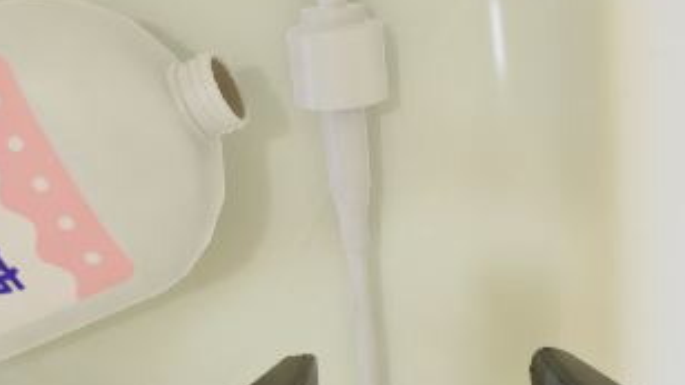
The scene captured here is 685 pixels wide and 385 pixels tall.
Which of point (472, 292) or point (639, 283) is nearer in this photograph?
point (639, 283)

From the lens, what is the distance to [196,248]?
0.687ft

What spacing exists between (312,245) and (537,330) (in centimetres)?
8.2

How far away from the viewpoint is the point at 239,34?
224 millimetres

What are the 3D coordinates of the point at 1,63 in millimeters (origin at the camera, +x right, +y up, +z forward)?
(-86, 33, 183)

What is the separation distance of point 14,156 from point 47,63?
0.03 m

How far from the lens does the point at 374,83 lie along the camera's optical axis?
205 millimetres

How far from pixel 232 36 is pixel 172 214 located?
6.3cm

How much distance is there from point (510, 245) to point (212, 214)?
96 millimetres

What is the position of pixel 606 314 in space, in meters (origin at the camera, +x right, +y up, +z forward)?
(0.069, -0.032, 0.182)

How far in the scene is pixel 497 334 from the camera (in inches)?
9.59

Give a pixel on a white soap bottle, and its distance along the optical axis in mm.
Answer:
(21,239), 195 mm

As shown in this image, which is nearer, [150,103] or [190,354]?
[150,103]

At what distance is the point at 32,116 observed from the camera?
0.18m

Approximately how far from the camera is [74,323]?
0.21 meters

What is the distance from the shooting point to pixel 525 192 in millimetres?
216

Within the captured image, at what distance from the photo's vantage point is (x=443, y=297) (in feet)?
0.81

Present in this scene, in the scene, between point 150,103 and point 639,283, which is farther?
point 150,103
